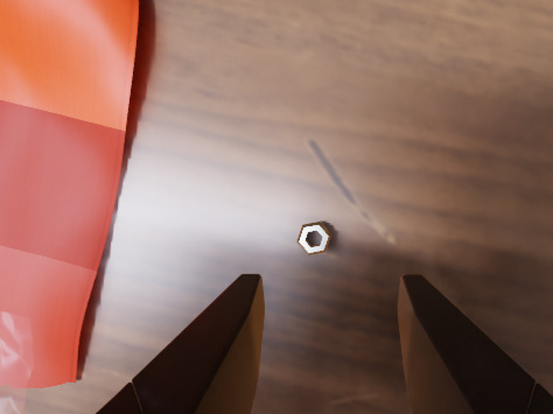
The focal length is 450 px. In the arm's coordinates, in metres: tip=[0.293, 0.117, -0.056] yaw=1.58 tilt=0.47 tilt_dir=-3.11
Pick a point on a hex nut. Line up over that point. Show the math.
Hex nut: pixel (305, 227)
Where the gripper would land: (331, 266)
Offset right in the image ~ -0.008 m
Offset up in the image ~ 0.011 m
Image right, in the arm's axes = (cos(yaw), sin(yaw)) = (cos(1.58), sin(1.58)) = (-0.009, 1.000)
Image up, in the arm's axes = (-sin(yaw), cos(yaw)) = (-1.000, -0.009)
Move = offset right * image right + offset up * image up = -0.008 * (-0.009, 1.000) + 0.011 * (-1.000, -0.009) = (-0.011, -0.008) m
Goal = tip + move = (0.293, 0.117) + (-0.011, -0.008) = (0.282, 0.109) m
Length of the move = sqrt((-0.011)**2 + (-0.008)**2) = 0.014 m
Already lined up (within 0.02 m)? 0.014 < 0.02, so yes
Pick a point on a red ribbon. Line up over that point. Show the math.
Red ribbon: pixel (72, 174)
Where the gripper would land: (331, 266)
Offset right in the image ~ -0.075 m
Offset up in the image ~ 0.027 m
Image right, in the arm's axes = (cos(yaw), sin(yaw)) = (cos(1.58), sin(1.58)) = (-0.009, 1.000)
Image up, in the arm's axes = (-sin(yaw), cos(yaw)) = (-1.000, -0.009)
Move = offset right * image right + offset up * image up = -0.075 * (-0.009, 1.000) + 0.027 * (-1.000, -0.009) = (-0.026, -0.075) m
Goal = tip + move = (0.293, 0.117) + (-0.026, -0.075) = (0.267, 0.042) m
Length of the move = sqrt((-0.026)**2 + (-0.075)**2) = 0.079 m
Already lined up (within 0.02 m)? 0.079 >= 0.02, so no
